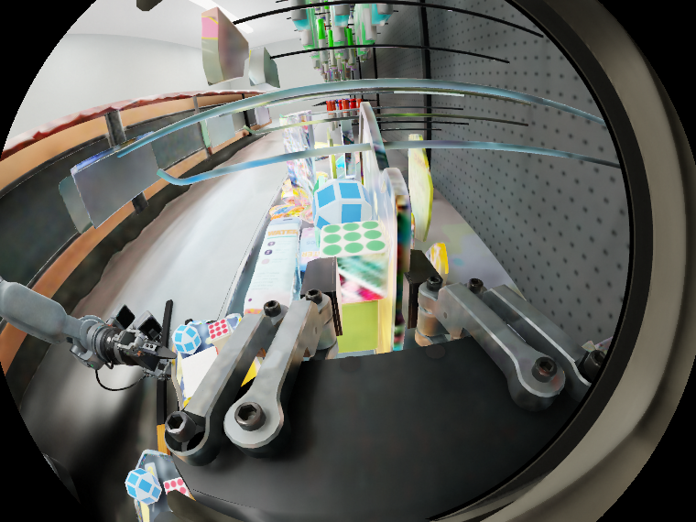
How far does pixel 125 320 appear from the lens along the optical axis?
34.1 centimetres

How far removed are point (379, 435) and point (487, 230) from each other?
49.7 centimetres

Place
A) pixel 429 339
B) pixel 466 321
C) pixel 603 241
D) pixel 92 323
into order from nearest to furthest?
pixel 466 321, pixel 429 339, pixel 603 241, pixel 92 323

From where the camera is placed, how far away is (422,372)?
0.05 metres

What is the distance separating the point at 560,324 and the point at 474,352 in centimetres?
33.6

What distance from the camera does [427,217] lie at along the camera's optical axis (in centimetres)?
25.6

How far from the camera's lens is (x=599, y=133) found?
0.14m

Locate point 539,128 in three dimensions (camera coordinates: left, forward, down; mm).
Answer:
(-264, 236, -181)

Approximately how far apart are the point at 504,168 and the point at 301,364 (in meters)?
0.45

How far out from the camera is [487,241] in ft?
1.46

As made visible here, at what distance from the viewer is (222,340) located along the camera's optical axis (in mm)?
296

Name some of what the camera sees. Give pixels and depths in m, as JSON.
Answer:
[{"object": "crinkled plastic pack", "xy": [304, 181], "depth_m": 0.515}, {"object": "grey hanging pack", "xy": [259, 73], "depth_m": 0.224}]

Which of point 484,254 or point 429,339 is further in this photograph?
point 484,254

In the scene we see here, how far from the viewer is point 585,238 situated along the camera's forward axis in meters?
0.20

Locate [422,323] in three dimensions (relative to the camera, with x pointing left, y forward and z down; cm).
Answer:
(-2.5, 7.8, 2.1)

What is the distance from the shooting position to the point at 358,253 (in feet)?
0.36

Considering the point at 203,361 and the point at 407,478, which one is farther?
the point at 203,361
